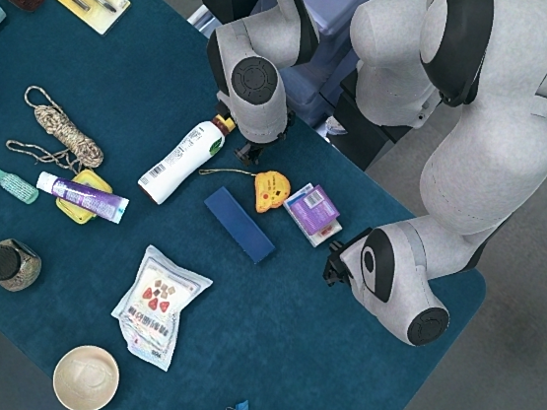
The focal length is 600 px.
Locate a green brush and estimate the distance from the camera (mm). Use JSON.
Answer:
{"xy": [19, 191], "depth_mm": 1186}

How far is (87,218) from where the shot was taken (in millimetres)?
1127

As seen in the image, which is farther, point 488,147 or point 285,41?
point 285,41

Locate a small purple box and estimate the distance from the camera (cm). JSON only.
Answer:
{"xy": [309, 208], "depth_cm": 111.7}

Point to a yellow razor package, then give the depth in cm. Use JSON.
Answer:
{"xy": [103, 5], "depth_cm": 125.5}

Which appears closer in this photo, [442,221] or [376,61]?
[442,221]

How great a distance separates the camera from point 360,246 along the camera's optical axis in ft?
3.17

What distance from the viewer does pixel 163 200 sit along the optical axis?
1.17 meters

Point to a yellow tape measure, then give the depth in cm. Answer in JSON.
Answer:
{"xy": [266, 188], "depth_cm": 116.9}

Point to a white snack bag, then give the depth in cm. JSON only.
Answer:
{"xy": [173, 284], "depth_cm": 112.9}

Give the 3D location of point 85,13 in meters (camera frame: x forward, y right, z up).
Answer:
(1.258, -0.398, 0.406)

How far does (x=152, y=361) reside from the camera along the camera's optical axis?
1.14m

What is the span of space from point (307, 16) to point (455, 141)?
0.40m

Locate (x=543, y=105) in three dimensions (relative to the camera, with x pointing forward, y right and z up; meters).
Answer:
(0.576, 0.264, 0.097)

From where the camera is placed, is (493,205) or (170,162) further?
(170,162)

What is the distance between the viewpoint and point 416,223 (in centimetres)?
88.6

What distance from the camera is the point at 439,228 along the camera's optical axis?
0.88 metres

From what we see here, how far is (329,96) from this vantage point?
62.15 inches

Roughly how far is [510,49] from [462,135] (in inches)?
3.89

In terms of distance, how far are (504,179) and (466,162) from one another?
0.133ft

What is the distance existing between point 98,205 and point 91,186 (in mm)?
48

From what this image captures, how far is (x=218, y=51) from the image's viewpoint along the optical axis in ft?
3.04

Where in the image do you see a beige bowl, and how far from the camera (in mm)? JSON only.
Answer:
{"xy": [95, 383], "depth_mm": 1142}
